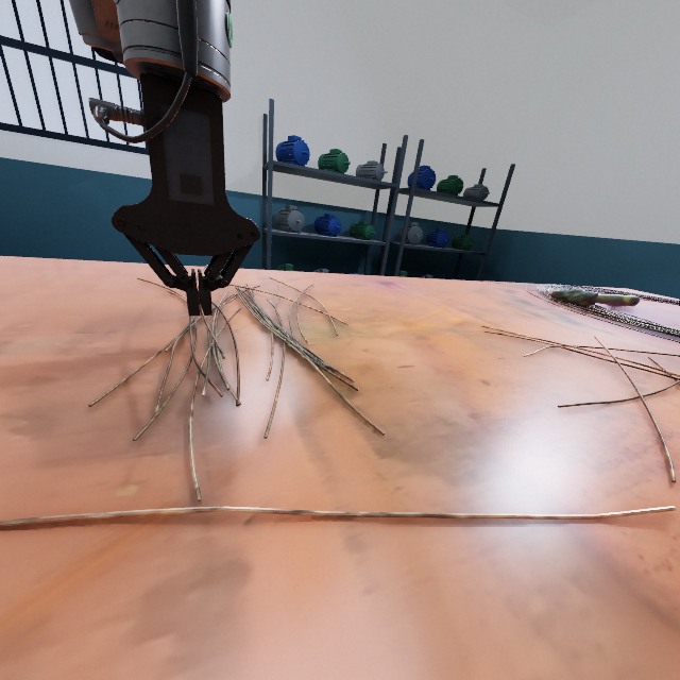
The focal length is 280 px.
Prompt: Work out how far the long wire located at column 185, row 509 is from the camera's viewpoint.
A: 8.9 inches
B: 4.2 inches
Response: B: 4.2 inches

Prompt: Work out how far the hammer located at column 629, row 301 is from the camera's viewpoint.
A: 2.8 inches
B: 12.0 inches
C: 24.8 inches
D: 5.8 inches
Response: C: 24.8 inches

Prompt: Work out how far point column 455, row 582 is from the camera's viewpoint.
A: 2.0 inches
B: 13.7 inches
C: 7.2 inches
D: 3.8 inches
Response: D: 3.8 inches

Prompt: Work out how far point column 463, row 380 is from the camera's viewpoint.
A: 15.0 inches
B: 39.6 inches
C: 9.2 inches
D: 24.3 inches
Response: C: 9.2 inches

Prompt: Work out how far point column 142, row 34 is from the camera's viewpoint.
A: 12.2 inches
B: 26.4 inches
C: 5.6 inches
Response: C: 5.6 inches

